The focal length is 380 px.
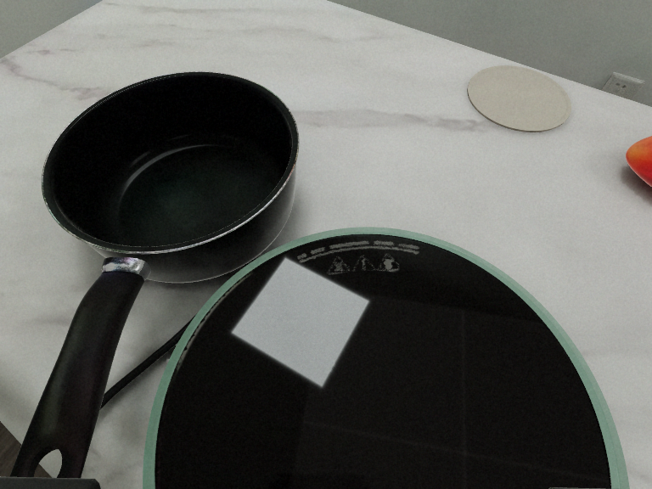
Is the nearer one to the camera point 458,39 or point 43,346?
point 43,346

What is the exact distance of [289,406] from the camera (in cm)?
21.8

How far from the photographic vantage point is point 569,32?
1079 mm

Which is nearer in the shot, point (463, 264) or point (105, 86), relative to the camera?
point (463, 264)

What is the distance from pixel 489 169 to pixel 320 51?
10.97 inches

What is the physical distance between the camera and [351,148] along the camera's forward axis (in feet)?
1.393

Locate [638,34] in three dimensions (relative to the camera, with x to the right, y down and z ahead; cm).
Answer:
(81.7, -54.9, 100.5)

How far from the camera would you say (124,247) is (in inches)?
10.42

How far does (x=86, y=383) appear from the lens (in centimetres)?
20.7

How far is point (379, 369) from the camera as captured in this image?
23.0 cm

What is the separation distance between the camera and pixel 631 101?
0.474 m

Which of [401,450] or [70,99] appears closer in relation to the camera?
[401,450]

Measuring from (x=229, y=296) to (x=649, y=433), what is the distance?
1.035 feet

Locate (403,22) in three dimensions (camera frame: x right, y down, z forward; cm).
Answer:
(26.0, -74.4, 129.0)

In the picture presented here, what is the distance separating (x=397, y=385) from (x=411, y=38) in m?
0.492

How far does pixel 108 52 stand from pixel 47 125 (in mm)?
144

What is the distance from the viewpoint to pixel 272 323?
24.4 centimetres
